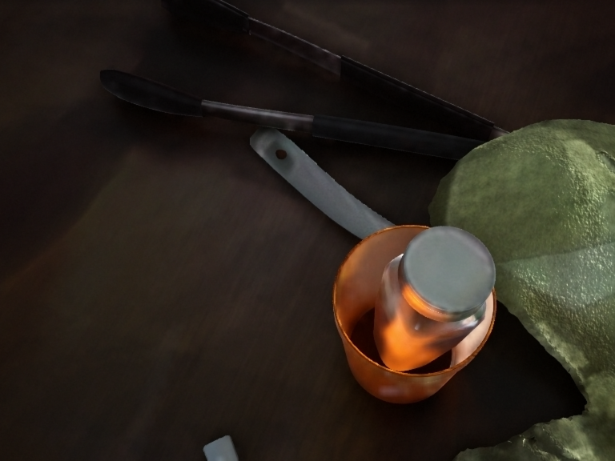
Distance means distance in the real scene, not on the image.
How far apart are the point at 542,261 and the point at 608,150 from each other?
7.1 centimetres

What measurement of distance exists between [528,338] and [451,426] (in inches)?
2.75

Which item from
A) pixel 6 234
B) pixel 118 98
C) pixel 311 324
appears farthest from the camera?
pixel 118 98

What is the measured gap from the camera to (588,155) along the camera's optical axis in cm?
36.6

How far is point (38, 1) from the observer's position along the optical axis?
1.762ft

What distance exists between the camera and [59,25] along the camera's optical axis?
0.525m

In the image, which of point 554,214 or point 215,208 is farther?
point 215,208

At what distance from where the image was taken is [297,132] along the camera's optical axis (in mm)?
473

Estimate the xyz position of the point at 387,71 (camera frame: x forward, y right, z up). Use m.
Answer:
(0.494, 0.058, 0.114)

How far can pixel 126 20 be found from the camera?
525 millimetres

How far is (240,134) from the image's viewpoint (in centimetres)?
47.4

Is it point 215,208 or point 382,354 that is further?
point 215,208

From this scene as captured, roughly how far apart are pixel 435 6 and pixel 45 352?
36.4cm

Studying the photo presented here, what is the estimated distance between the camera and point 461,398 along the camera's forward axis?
15.21 inches

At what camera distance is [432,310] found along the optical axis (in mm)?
299

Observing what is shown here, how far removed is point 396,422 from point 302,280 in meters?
0.101

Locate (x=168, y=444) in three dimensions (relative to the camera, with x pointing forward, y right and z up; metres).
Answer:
(0.381, -0.076, -0.117)
